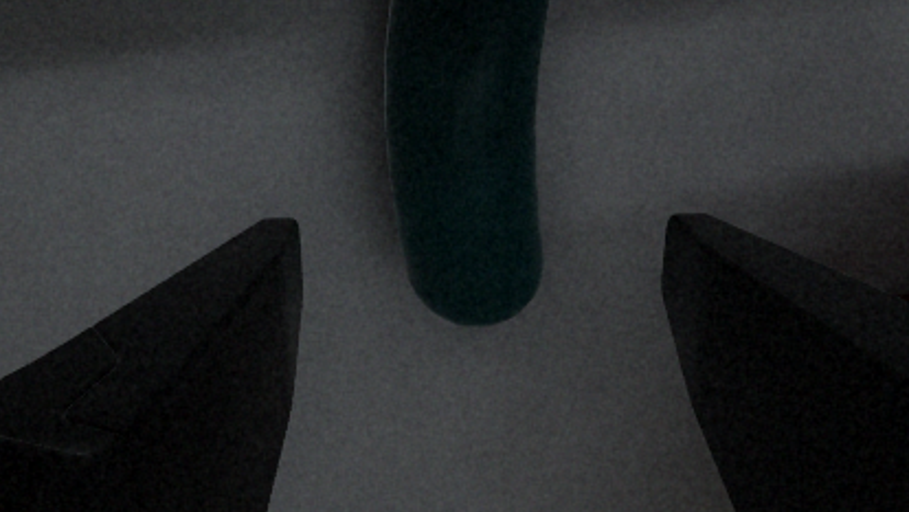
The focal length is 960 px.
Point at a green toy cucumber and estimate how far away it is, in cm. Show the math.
Pixel: (453, 67)
Edges: (384, 90), (537, 98)
Size in pixels = sqrt((537 - 384)^2 + (98 - 90)^2) = 153 px
Actual size: about 2.3 cm
Distance = focal length * actual size / size in pixels = 960 * 2.3 / 153 = 14.4 cm
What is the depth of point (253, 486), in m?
0.09
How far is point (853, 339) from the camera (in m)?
0.07
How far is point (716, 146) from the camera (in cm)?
17.0
